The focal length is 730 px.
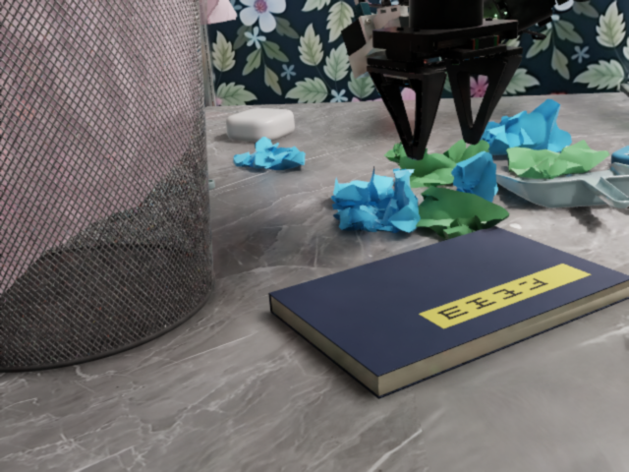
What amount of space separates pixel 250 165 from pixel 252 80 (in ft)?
1.663

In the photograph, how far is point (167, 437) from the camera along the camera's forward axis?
0.380m

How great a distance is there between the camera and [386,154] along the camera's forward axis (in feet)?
2.528

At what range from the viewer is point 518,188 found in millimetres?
695

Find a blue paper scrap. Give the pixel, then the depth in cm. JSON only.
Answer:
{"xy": [368, 204], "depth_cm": 70.1}

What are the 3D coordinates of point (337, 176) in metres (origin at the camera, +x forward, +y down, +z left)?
(0.822, -0.067, -0.026)

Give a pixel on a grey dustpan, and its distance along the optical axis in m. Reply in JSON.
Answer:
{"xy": [586, 192], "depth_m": 0.657}

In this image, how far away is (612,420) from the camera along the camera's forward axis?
0.367 m

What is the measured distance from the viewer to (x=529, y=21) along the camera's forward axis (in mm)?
915

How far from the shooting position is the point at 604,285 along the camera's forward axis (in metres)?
0.477

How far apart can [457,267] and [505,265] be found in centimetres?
3.4

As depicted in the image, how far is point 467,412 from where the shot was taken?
15.03 inches

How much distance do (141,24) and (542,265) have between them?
1.027 feet

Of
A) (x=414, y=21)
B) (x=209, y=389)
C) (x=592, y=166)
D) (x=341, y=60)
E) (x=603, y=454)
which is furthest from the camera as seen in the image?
(x=341, y=60)

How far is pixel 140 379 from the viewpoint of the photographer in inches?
17.22

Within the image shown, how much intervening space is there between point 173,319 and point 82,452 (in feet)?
0.469

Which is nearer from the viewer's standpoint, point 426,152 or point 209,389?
point 209,389

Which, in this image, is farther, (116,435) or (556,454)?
(116,435)

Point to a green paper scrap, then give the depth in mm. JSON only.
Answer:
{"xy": [479, 213], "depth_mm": 609}

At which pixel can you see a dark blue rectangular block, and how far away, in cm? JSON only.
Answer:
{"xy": [487, 297], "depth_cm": 47.3}

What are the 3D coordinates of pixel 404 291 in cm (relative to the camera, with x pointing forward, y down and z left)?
(49.1, 3.8, -6.1)

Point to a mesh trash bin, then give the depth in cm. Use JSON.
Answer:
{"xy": [89, 295], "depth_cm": 44.4}
